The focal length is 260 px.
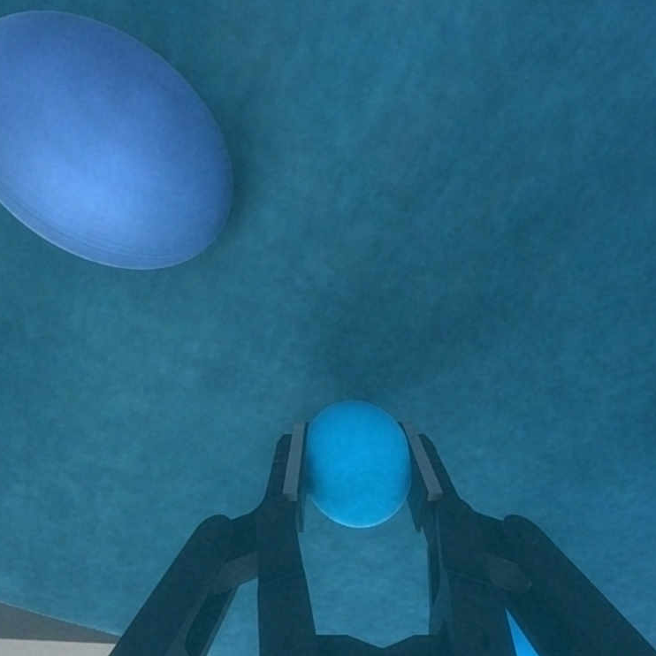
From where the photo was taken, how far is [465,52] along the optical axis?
0.308ft

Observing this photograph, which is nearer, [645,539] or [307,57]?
[307,57]

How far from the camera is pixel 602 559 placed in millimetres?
214

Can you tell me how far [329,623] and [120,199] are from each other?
38.4 cm

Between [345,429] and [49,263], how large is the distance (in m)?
0.162

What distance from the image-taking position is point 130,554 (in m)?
0.219

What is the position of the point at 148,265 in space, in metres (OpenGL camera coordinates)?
(-0.058, 0.020, -0.083)

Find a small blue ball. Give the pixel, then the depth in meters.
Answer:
(374, 464), 0.097 meters

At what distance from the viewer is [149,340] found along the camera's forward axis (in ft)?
0.464

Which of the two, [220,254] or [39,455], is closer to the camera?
[220,254]

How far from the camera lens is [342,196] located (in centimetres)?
11.3

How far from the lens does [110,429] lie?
166 mm

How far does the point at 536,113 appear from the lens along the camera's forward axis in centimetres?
10.1

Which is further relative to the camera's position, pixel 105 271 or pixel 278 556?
pixel 105 271

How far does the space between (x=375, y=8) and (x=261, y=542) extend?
0.181 meters

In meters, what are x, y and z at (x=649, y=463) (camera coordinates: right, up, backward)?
(0.212, -0.089, -0.173)

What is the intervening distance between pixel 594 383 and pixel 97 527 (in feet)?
1.188

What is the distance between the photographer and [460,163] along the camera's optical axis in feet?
0.353
